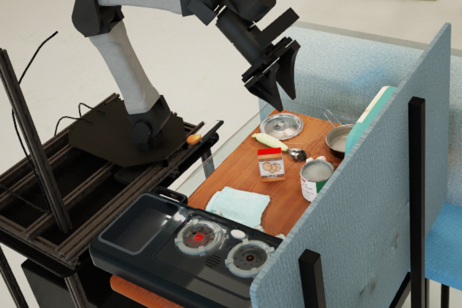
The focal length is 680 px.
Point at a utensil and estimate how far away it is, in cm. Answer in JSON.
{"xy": [297, 154], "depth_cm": 143.5}
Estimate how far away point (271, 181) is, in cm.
139.1
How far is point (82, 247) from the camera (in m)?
1.33
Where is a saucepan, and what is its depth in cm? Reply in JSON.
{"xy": [335, 143], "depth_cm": 147.0}
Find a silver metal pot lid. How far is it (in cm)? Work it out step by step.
Position in the image: (280, 121)
Edge pixels: (259, 126), (303, 126)
Span in the image = 303 - 259 = 44 px
Physical span ≈ 10.1 cm
Depth = focal length × physical span / span in the image = 680 × 10.1 / 44 = 156.1 cm
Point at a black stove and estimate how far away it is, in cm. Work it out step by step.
Position in the image: (192, 256)
Edge pixels: (168, 299), (208, 211)
Span in the image = √((208 - 168)² + (299 - 211)²) = 97 px
Physical span ≈ 18.2 cm
Depth = focal length × physical span / span in the image = 680 × 18.2 / 97 = 127.6 cm
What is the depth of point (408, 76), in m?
1.09
